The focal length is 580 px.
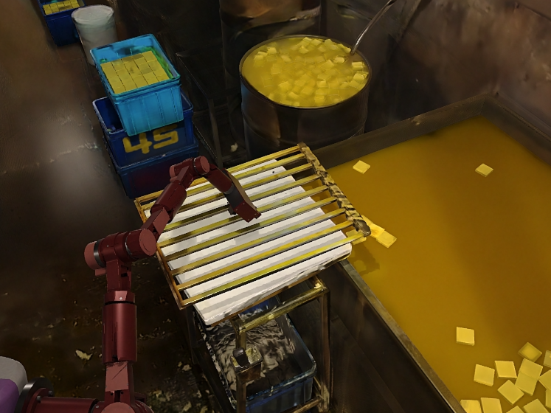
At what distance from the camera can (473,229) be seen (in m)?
2.057

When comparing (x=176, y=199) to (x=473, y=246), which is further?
(x=473, y=246)

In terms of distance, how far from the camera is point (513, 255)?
1.972 m

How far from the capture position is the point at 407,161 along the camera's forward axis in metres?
2.314

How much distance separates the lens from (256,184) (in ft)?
6.221

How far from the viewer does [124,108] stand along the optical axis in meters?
2.821

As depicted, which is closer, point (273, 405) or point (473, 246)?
point (473, 246)

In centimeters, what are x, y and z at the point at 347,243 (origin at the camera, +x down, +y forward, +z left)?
(11.6, 180.1, -22.6)

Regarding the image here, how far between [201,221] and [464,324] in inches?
35.16

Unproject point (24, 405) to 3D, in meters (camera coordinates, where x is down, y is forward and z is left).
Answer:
(0.415, 1.199, 0.522)

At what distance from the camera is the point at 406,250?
1.996m

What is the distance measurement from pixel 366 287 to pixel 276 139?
2.871 ft

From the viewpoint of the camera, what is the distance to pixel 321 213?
1.895 metres

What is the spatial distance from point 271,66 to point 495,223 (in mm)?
1115

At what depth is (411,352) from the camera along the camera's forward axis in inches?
62.71

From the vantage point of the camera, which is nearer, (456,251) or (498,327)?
(498,327)

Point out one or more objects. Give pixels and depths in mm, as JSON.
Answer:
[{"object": "yellow tofu block", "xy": [492, 405], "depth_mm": 1596}, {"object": "light blue crate", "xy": [140, 110], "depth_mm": 2869}, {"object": "yellow slatted rack", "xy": [328, 183], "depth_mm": 1879}]

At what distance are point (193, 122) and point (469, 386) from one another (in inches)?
97.80
